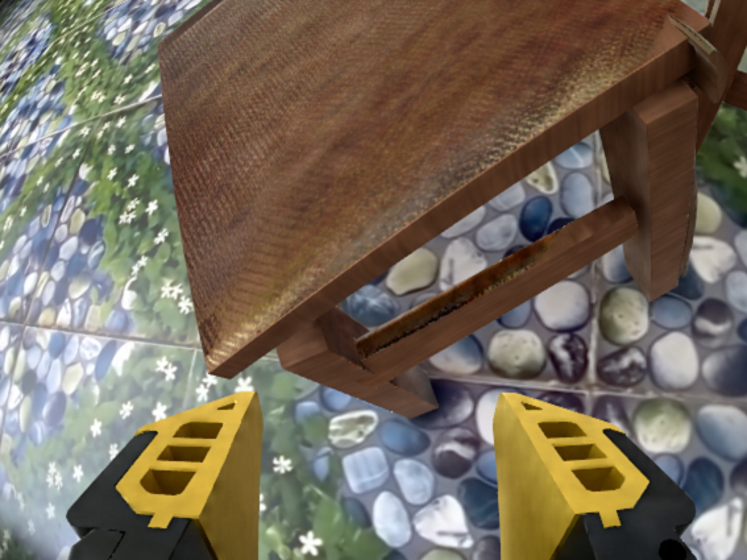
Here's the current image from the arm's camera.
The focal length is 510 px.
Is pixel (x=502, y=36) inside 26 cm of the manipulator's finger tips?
yes

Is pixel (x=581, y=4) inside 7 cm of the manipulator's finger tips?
no

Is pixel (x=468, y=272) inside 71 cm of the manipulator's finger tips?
yes

